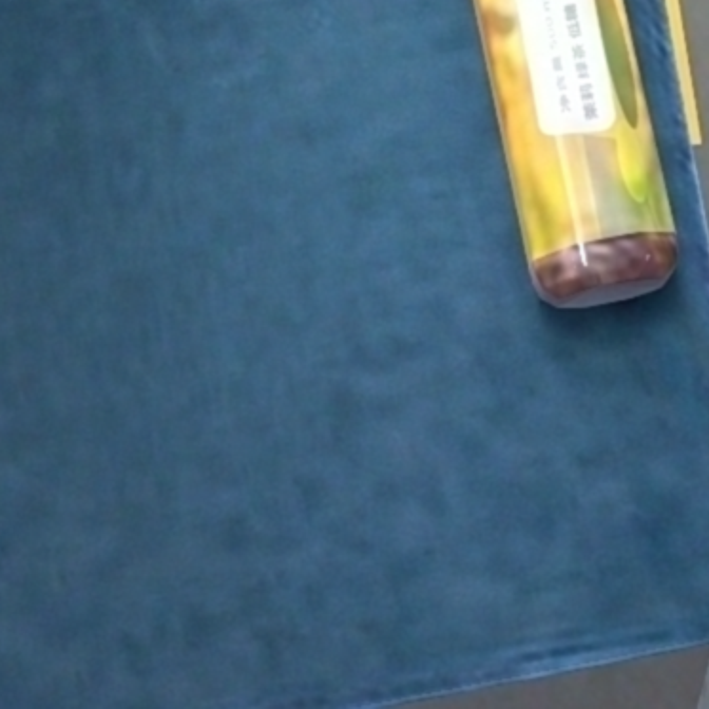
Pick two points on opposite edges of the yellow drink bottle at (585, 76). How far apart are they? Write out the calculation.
Actual span ≈ 6.1 cm
Opposite edges: (494, 97), (638, 65)
Span in the image = √((638 − 494)² + (97 − 65)²) = 148 px
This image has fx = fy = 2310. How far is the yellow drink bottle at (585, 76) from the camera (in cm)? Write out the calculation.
Distance = focal length × actual span / span in the image = 2310 × 6.1 / 148 = 95.2 cm
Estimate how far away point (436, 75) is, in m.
1.004
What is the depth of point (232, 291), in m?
0.978
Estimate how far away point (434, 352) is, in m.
0.971
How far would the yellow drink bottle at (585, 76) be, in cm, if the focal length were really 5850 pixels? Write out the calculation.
Distance = focal length × actual span / span in the image = 5850 × 6.1 / 148 = 241.1 cm
